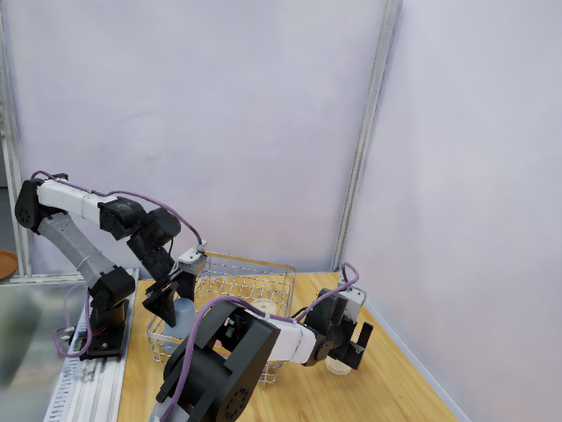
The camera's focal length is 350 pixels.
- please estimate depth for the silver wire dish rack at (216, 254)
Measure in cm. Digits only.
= 111.8
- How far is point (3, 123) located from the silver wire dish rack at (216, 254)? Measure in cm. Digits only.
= 66.7
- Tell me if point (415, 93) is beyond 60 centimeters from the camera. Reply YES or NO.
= YES
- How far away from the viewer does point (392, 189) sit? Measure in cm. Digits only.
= 110.2
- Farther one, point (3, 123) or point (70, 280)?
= point (70, 280)
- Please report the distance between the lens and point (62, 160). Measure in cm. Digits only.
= 100.7
